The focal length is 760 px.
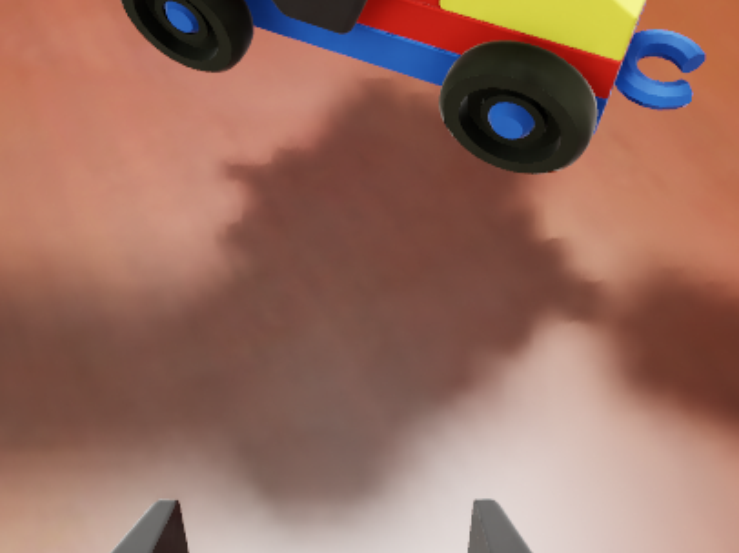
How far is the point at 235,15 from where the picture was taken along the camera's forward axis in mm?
143

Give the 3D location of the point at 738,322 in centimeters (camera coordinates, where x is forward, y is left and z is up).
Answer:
(21.6, -10.4, -1.3)

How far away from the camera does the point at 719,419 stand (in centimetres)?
20.4

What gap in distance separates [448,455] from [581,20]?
0.121 meters

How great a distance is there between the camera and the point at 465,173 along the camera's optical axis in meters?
0.242

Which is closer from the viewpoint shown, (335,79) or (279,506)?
(279,506)

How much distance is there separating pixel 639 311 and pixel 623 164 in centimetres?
5.1

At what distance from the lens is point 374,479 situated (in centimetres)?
19.9

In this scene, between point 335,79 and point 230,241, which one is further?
point 335,79

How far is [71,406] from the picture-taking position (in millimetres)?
210

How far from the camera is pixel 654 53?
141 mm

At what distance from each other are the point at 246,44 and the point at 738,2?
0.206 meters

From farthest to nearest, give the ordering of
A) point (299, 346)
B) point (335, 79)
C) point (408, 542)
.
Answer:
point (335, 79) → point (299, 346) → point (408, 542)

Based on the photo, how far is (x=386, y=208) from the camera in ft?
0.777

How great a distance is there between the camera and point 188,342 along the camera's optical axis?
0.715 feet

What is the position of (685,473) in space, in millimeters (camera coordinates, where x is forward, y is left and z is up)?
(197, -81, -51)

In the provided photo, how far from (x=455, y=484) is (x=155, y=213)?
12.3 centimetres

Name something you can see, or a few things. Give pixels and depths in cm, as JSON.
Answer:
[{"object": "black wheel", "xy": [561, 115], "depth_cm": 12.6}]
